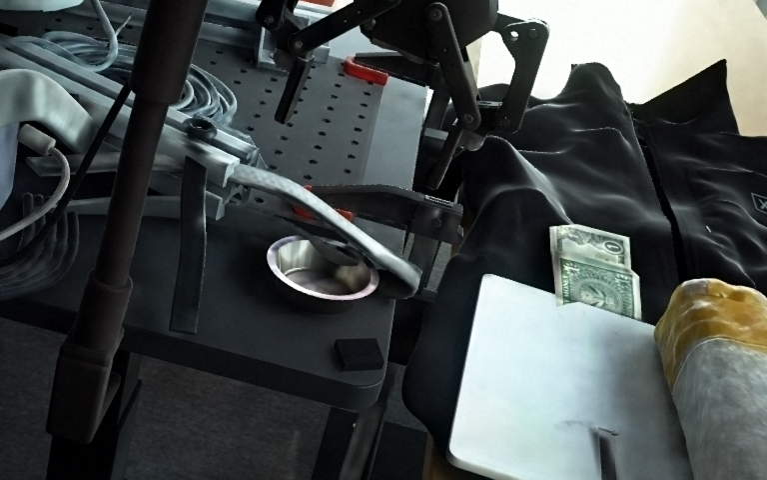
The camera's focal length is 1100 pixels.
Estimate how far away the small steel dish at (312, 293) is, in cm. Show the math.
True size ≈ 6.4 cm
Edge pixels: (267, 262), (374, 289)
Apparent size = √((374 - 267)² + (289 - 262)²) = 110 px
Distance from the camera = focal length × true size / apparent size = 1100 × 6.4 / 110 = 64.0 cm
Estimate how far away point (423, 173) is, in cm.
98.2
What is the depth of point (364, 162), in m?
0.805
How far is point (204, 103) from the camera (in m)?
0.780
